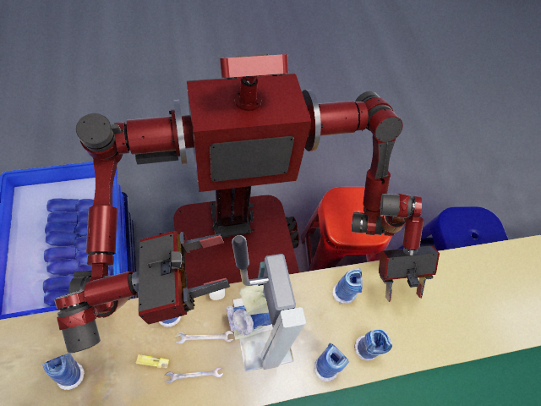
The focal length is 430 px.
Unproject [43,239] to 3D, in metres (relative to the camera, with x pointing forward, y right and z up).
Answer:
(1.836, -0.963, -0.156)

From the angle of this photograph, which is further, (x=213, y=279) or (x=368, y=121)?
(x=213, y=279)

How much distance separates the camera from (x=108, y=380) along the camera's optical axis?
4.032 ft

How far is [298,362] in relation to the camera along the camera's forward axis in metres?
1.30

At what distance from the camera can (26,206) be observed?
1.91 meters

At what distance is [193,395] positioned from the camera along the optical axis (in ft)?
4.03

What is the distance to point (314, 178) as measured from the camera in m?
2.70

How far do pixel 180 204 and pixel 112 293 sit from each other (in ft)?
5.74

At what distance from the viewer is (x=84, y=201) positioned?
1.89 m

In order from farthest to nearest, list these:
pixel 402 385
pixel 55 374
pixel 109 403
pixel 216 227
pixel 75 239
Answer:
pixel 216 227
pixel 75 239
pixel 402 385
pixel 109 403
pixel 55 374

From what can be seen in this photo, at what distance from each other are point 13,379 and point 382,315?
1.10 metres

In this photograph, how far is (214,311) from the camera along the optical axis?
4.462ft

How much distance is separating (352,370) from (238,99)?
861 mm

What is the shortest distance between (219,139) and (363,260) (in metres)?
1.54

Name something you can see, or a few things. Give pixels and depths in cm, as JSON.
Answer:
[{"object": "steel wrench", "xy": [177, 376], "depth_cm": 124.6}, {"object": "press", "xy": [267, 346], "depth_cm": 112.6}, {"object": "blue crate", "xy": [130, 222], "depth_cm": 232.5}]

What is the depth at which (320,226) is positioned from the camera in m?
2.03

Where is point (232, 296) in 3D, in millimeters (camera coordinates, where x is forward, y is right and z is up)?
(1391, -124, -300)

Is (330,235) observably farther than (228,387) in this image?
Yes
